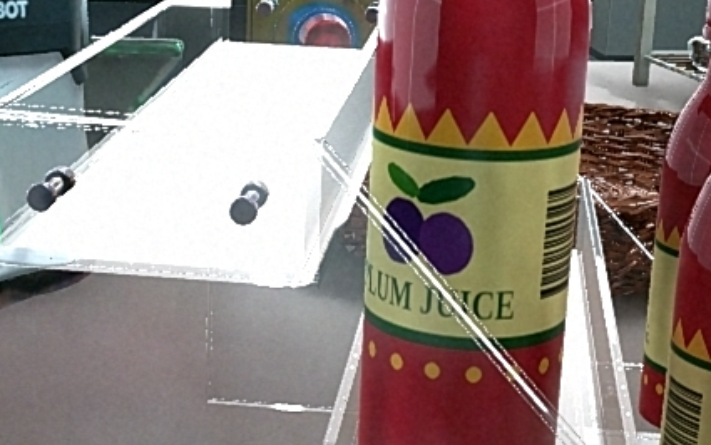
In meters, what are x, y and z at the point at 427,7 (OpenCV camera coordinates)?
(0.015, -0.046, 0.335)

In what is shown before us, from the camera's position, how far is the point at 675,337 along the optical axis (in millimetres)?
447

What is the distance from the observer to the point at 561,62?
33.9 cm

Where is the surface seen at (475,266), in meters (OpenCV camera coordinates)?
(0.026, 0.010, 0.345)

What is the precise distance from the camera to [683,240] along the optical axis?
44.3 cm

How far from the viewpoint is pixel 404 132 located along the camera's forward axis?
13.57 inches

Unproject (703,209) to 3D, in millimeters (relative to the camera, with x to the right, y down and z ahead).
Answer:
(96, -4, 434)

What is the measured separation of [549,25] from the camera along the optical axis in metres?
0.34

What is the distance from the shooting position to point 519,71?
33.4 cm

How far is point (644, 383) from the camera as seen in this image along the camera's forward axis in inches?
22.22

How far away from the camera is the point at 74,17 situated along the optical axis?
77.6 cm

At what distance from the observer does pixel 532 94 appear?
33.7 centimetres
